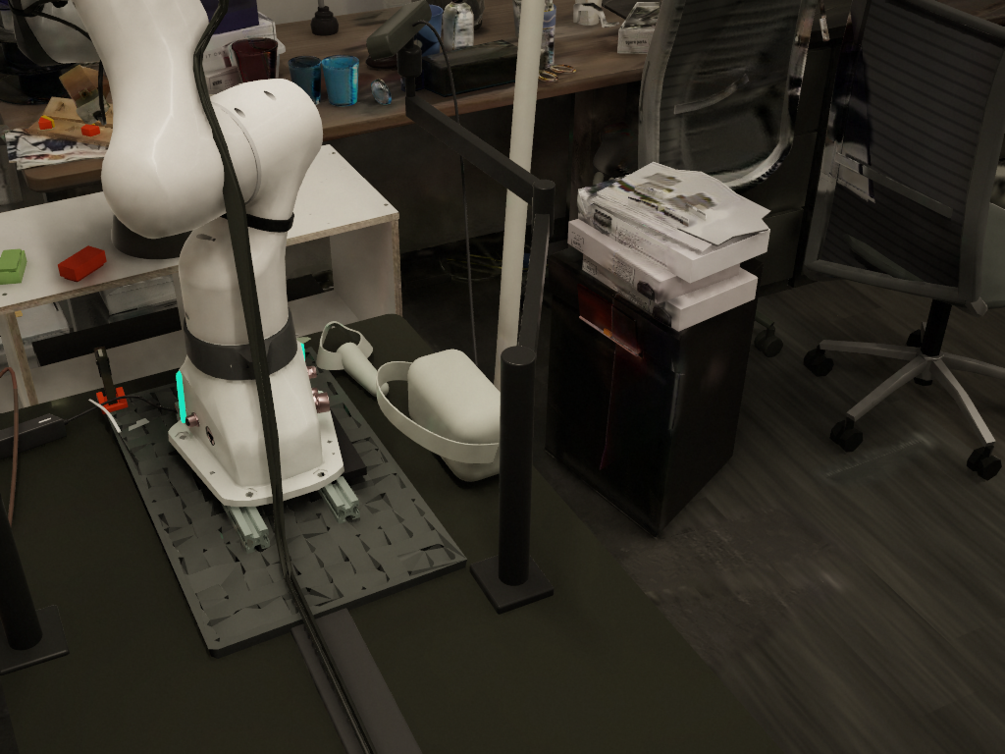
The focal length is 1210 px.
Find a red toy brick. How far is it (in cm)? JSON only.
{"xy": [85, 256], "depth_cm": 177.7}
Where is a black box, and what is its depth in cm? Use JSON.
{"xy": [659, 385], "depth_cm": 237.6}
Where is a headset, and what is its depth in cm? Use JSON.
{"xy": [466, 420], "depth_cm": 132.8}
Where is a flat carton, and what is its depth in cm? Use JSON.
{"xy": [657, 280], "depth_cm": 222.6}
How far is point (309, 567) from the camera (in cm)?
125.1
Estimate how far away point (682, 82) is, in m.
2.675
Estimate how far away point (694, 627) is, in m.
2.356
